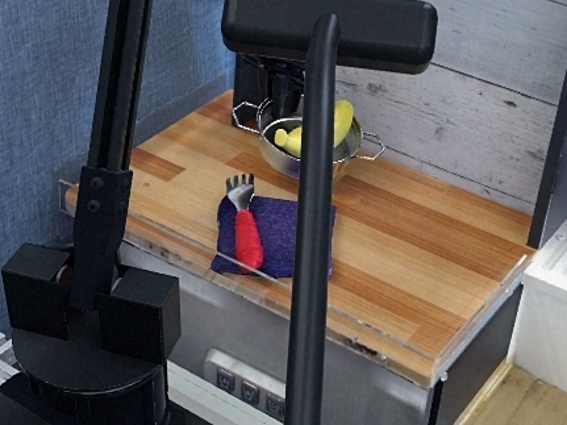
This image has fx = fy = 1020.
1. the camera and the surface at (308,346) less than 20 inches apart?
yes
2. the camera and the fork at pixel (254,253) less than 83 inches apart?
yes
3. the camera and the surface at (378,274) less than 20 inches apart?
no
4. the camera and the surface at (282,176) less than 90 inches apart?
yes
5. the camera and the surface at (151,280) less than 20 inches apart?
no
6. the camera and the surface at (190,292) less than 70 inches apart?
yes
